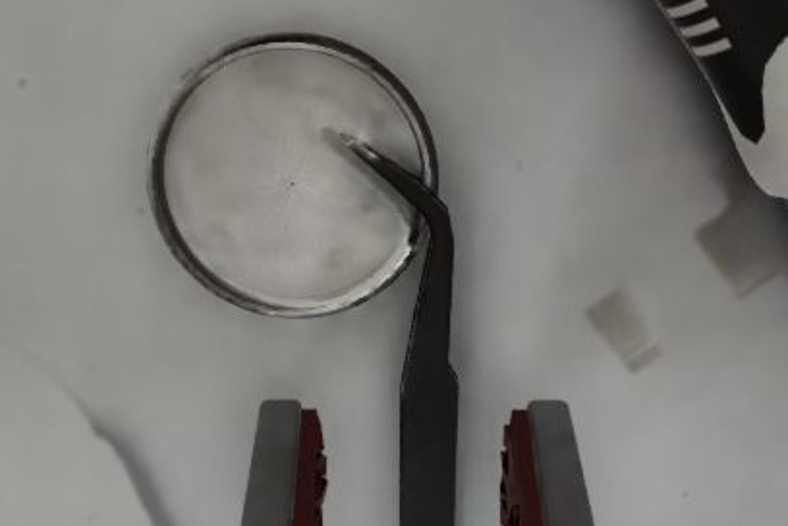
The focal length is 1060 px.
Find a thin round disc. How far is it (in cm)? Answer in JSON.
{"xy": [232, 217], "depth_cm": 14.9}
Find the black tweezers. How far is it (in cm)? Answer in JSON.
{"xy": [423, 505], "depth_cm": 16.3}
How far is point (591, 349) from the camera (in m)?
0.158
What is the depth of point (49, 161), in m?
0.148
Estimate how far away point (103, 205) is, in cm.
15.0
